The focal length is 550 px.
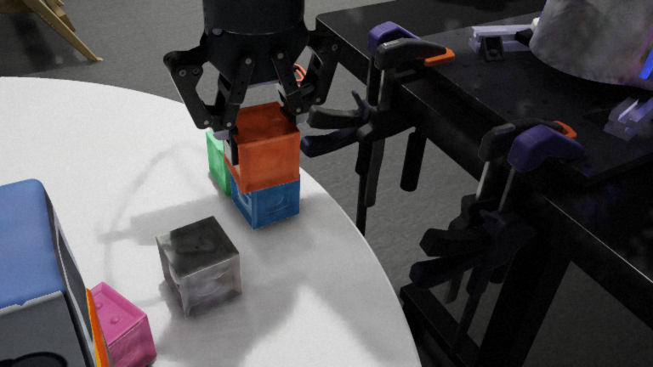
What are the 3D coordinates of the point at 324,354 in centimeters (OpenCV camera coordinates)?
(-0.2, 14.0, 45.3)

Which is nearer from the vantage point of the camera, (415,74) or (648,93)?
(648,93)

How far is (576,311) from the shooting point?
4.696 feet

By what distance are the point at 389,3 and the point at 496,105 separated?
319 mm

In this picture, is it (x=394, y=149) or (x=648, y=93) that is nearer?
(x=648, y=93)

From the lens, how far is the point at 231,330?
0.47 metres

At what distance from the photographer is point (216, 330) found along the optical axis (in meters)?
0.47

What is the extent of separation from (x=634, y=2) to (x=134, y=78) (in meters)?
2.07

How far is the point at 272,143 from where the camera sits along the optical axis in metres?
0.46

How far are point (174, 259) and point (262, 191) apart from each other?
0.386ft

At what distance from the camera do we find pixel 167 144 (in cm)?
67.0

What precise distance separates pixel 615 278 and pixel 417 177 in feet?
1.13

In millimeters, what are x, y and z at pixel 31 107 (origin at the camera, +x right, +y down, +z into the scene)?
(-383, -99, 721)

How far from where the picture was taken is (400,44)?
1.999 ft

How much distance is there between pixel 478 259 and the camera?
539 millimetres

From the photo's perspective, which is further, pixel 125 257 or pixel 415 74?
pixel 415 74

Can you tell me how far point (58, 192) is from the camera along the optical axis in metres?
0.59

